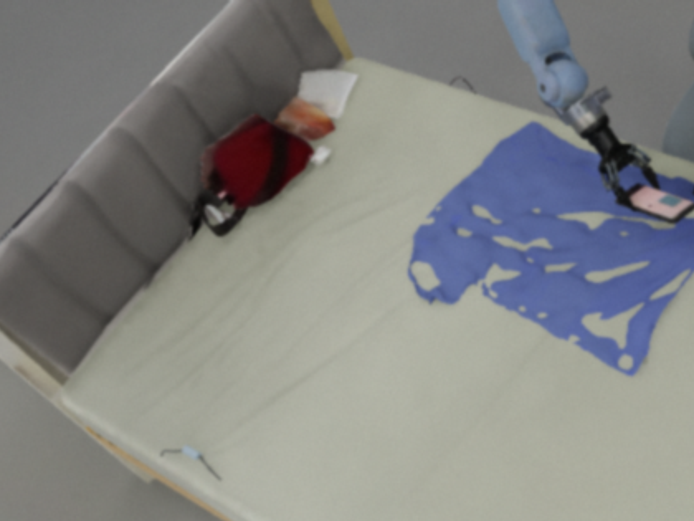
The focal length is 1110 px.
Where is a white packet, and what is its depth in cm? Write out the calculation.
Position in the image: (324, 91)
Endpoints: (299, 84), (346, 96)
Size in pixels = sqrt((346 - 299)^2 + (96 - 84)^2) = 49 px
Physical size ≈ 12.3 cm
Distance from the camera = focal length * physical size / size in pixels = 1110 * 12.3 / 49 = 278.6 cm
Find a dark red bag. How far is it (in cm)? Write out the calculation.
Position in the image: (243, 172)
Endpoints: (221, 137), (269, 200)
Size in pixels = sqrt((269 - 221)^2 + (200 - 137)^2) = 79 px
Physical size ≈ 18.5 cm
Distance from the camera = focal length * physical size / size in pixels = 1110 * 18.5 / 79 = 259.9 cm
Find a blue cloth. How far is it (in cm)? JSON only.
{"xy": [564, 174], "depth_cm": 254.1}
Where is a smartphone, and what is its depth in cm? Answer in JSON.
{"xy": [643, 204], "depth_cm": 228.0}
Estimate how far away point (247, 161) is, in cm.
266.1
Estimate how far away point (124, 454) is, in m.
2.583
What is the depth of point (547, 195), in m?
2.517
